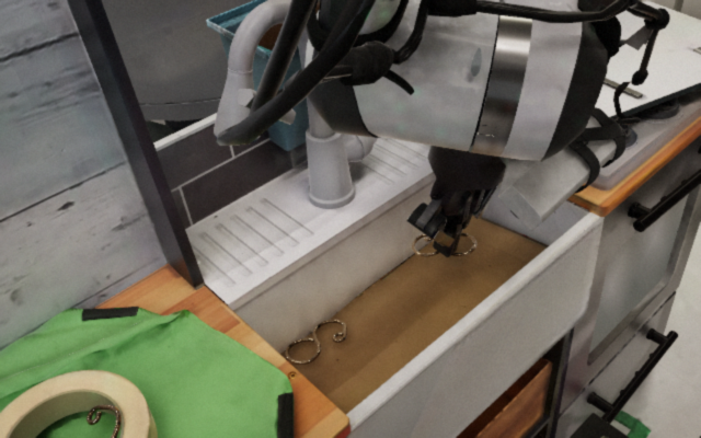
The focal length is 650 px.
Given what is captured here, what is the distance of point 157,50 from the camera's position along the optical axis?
992 millimetres

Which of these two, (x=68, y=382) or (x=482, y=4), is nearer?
(x=482, y=4)

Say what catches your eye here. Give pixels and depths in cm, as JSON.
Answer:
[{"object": "dark brown hook", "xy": [100, 414], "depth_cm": 45.0}]

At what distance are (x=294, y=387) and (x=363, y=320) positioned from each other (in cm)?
18.6

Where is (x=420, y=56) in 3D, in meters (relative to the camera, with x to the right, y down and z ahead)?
(0.040, -0.093, 0.372)

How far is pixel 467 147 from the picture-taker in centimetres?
40.8

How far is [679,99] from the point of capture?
73.1cm

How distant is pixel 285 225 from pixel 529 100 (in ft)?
1.068

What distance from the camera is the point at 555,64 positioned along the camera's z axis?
0.367 m

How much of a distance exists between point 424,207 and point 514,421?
33.8 cm

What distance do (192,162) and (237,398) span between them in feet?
0.778

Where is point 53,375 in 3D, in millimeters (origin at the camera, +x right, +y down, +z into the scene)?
(-228, 119, 497)

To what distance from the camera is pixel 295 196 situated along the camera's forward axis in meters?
0.675

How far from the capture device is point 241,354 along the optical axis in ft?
1.693

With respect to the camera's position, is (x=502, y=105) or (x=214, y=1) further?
(x=214, y=1)

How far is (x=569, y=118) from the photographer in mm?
376

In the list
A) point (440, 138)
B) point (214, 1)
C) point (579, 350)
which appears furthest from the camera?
point (214, 1)

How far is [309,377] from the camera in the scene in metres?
0.616
